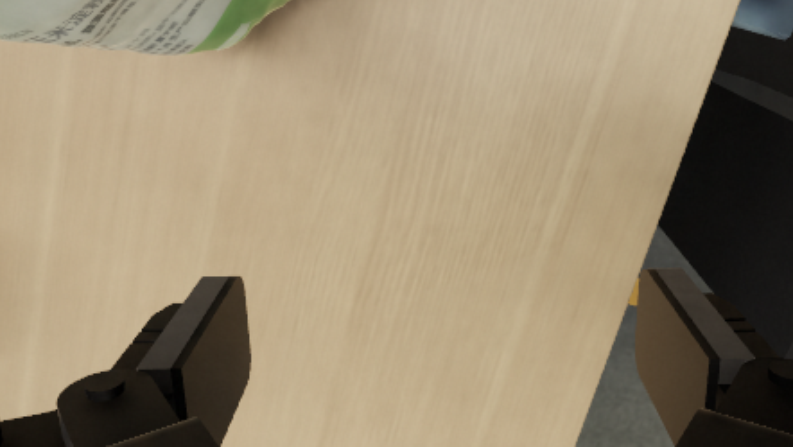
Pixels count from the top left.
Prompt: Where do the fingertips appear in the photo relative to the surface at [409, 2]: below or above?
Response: below

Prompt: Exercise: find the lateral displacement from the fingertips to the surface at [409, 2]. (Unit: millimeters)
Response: 13 mm to the left

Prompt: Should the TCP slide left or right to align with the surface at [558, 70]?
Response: right

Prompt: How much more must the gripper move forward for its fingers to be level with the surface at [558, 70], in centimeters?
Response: 28.9 cm

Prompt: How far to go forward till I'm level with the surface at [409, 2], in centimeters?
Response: 28.8 cm

